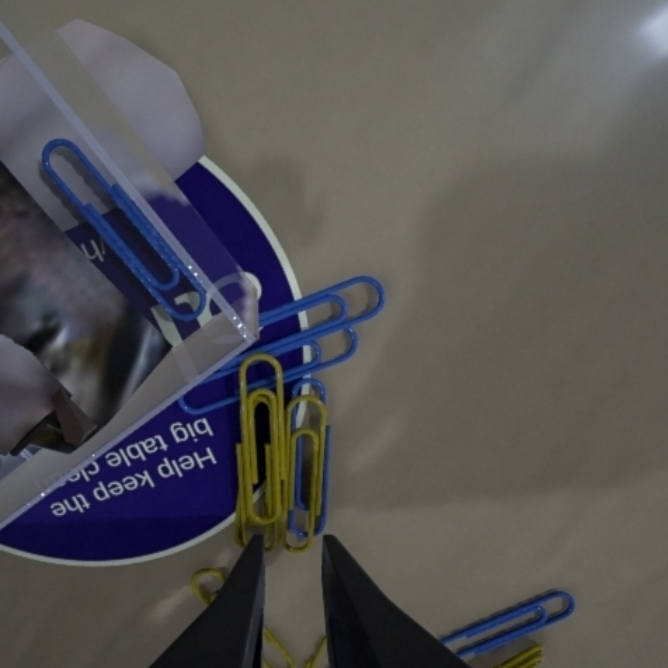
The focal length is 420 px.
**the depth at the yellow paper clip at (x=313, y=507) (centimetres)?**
~11.9 cm

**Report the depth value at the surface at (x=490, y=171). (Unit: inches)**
~4.2 in

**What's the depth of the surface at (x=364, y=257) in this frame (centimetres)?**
~10.6 cm

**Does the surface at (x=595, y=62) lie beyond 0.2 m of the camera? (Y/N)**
N

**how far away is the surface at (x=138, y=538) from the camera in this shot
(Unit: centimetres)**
~11.8 cm

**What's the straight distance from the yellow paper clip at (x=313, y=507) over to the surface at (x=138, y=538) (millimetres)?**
~54 mm

